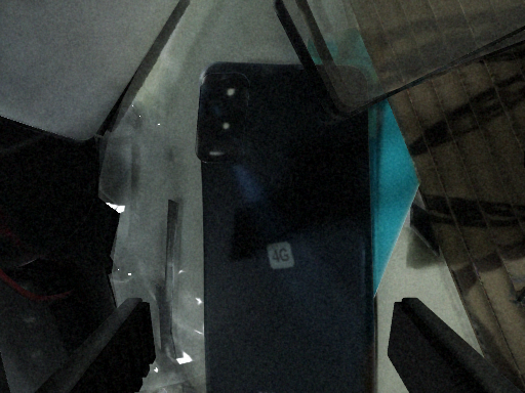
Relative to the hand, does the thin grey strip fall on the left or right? left
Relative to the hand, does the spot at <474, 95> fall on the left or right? right
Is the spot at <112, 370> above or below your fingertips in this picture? below
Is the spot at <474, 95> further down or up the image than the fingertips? up
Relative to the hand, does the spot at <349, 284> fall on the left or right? right
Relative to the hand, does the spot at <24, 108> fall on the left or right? left
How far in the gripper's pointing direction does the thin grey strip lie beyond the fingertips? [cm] 4.1
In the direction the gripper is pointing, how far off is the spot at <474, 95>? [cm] 3.4
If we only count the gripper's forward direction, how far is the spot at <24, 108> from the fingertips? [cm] 3.7
